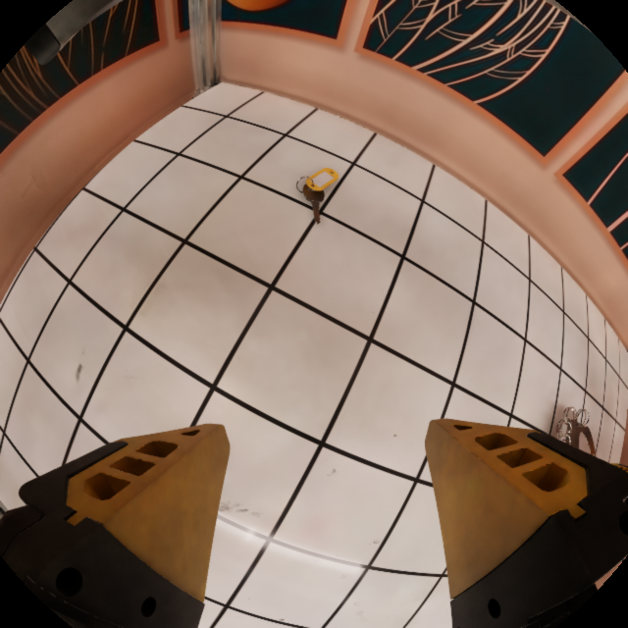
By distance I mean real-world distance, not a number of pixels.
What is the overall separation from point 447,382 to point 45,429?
40.7 centimetres

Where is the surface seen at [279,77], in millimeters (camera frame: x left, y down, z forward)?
(61, -412, 346)

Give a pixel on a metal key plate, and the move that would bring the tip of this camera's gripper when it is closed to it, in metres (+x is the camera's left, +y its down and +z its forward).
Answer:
[575,435], offset (-0.328, 0.111, 0.119)

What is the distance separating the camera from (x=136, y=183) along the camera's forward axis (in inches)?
9.89

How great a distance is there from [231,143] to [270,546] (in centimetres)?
43.5

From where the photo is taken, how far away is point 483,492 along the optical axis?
46 millimetres

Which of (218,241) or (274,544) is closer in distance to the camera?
(274,544)

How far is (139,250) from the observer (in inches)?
9.01

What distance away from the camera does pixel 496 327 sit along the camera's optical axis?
271 millimetres

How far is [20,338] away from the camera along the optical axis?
17.4 centimetres

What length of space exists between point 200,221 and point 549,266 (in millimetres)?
514

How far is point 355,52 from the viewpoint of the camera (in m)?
0.263

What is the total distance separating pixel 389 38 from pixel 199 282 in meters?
0.400

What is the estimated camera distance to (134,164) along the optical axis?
0.260m

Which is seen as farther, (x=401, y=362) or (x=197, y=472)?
(x=401, y=362)

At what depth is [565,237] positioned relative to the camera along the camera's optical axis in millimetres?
332

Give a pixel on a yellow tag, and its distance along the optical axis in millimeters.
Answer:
(320,177), 282 millimeters

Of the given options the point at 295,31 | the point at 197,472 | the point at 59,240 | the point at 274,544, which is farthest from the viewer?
the point at 295,31

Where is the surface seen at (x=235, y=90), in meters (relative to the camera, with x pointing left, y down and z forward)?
(0.129, -0.371, 0.334)
